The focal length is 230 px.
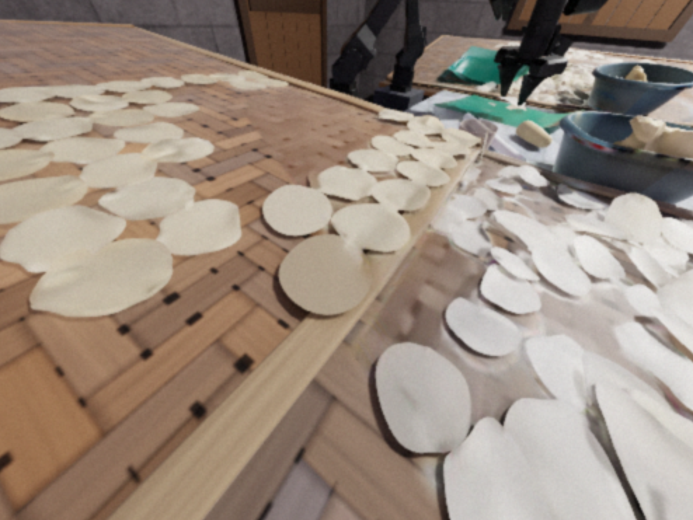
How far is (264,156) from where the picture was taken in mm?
243

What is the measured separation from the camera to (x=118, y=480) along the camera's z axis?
0.251 ft

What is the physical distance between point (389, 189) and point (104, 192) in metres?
0.234

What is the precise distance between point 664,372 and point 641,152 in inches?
11.86

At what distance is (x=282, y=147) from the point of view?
262 mm

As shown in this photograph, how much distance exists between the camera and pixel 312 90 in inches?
17.31

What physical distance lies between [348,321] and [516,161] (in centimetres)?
40.1

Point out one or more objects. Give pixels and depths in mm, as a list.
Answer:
- woven tray (230,338): 113 mm
- thin white disc (571,495): 99 mm
- light dough (679,143): 281 mm
- dough disc (80,258): 128 mm

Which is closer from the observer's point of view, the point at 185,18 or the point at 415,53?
the point at 415,53

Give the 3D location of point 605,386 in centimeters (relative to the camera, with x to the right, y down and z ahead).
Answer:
(14.7, 7.2, 13.2)

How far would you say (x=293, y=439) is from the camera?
0.342 ft

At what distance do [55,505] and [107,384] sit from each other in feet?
0.117

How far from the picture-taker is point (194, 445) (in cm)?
8.3

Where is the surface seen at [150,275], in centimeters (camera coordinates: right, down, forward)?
(-11.2, 0.9, 12.7)

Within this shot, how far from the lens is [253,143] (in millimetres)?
259

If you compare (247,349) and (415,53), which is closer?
(247,349)

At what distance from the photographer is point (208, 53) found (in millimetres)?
535

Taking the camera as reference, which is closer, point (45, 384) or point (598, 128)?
point (45, 384)
